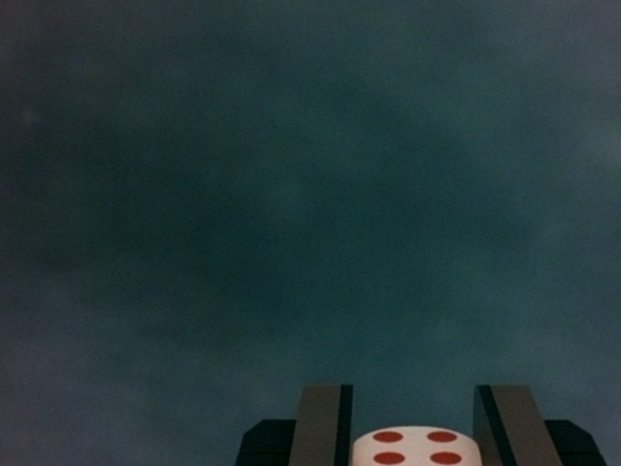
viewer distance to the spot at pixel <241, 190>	21.3 cm
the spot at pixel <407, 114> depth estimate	20.9 cm
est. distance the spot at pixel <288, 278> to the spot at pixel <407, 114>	3.6 cm
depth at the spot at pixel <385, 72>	20.8 cm
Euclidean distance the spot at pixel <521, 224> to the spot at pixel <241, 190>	4.9 cm
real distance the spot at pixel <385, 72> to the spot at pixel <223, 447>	7.4 cm
